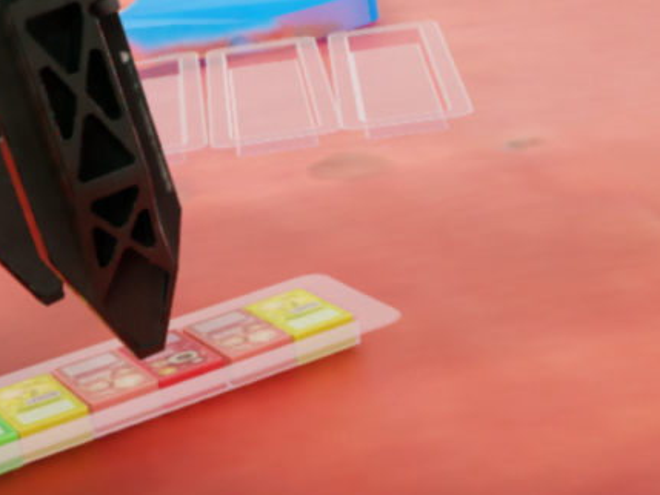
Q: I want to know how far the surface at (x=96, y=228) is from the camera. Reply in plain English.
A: 33.5cm.
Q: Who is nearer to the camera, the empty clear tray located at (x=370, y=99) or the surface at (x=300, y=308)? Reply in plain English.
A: Pretty sure it's the surface at (x=300, y=308).
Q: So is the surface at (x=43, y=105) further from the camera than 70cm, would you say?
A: no
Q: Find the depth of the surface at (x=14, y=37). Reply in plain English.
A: It's roughly 31.3cm from the lens.
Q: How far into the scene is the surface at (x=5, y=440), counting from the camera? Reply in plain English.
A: Maybe 36.0cm.
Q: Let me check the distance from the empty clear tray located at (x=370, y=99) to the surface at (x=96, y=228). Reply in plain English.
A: Roughly 27.5cm in a straight line.
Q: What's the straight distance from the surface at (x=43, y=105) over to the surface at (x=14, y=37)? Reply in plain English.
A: They're about 1.3cm apart.
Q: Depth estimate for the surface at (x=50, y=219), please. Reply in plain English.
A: Roughly 32.8cm from the viewpoint.
